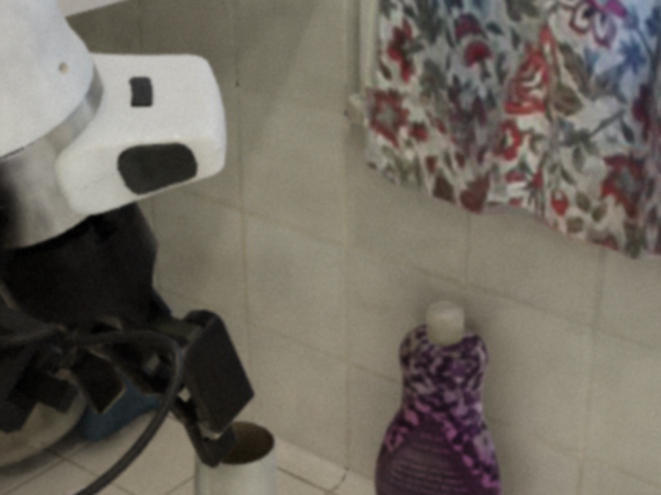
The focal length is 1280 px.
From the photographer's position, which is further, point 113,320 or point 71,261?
point 113,320

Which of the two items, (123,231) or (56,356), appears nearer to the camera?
(56,356)

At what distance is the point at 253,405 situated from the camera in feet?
3.935

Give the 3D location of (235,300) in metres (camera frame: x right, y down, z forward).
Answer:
(-0.086, 0.048, 1.163)

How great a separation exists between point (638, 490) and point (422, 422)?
0.554ft

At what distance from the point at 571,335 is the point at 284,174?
0.281 metres

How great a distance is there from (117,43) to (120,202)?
63.6 cm

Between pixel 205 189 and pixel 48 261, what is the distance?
0.590 m

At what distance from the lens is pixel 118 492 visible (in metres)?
1.137

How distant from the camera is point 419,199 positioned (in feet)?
3.226

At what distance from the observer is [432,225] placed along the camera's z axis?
98.4 centimetres

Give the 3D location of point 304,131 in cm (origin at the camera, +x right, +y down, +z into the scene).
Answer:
(-2.1, -9.3, 103.6)

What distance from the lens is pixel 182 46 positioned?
1091 mm

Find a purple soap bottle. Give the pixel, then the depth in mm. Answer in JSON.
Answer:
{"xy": [437, 423], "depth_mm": 970}

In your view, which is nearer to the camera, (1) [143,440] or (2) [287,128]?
(1) [143,440]

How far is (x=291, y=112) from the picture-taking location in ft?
3.404

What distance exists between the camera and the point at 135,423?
1236mm

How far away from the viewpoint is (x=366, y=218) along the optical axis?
102.5 cm
